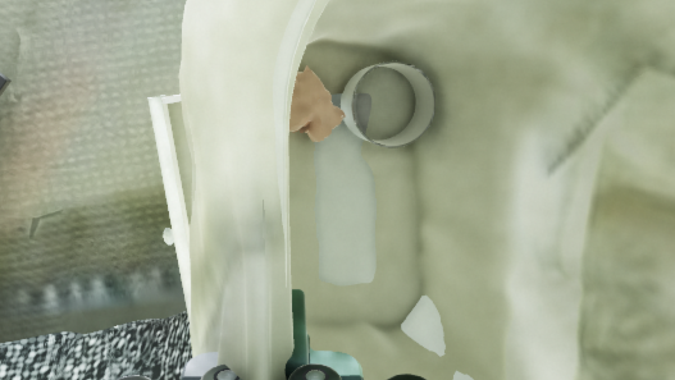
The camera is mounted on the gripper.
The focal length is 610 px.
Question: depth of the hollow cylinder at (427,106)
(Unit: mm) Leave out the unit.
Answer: 399

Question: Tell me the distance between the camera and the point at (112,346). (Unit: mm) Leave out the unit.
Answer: 706

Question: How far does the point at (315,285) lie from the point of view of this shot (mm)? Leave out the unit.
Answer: 433

